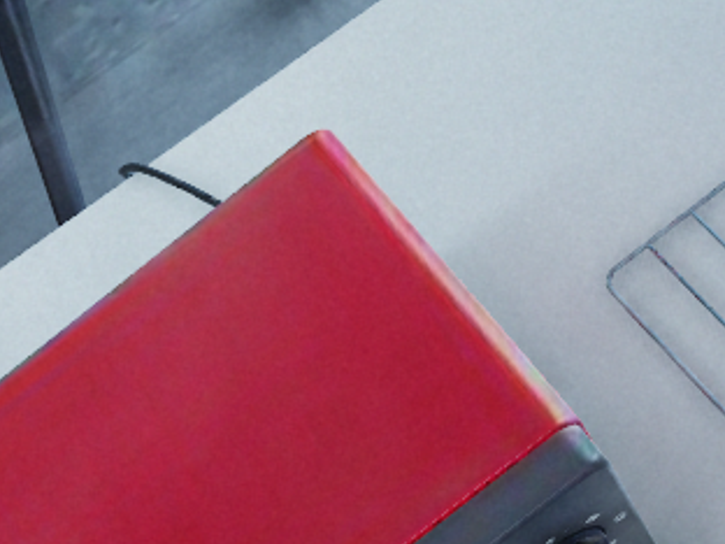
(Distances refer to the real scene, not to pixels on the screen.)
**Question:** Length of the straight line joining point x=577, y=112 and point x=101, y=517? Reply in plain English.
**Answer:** Looks like 35.9cm.

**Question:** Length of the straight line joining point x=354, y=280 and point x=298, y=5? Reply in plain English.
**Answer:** Looks like 122.8cm.

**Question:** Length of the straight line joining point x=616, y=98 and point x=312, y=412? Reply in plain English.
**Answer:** Looks like 31.5cm.

